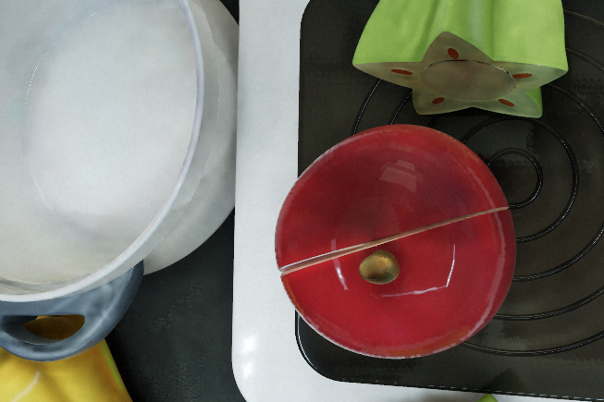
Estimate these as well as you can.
the red apple seen at (379, 315) major axis length - 4.6 cm
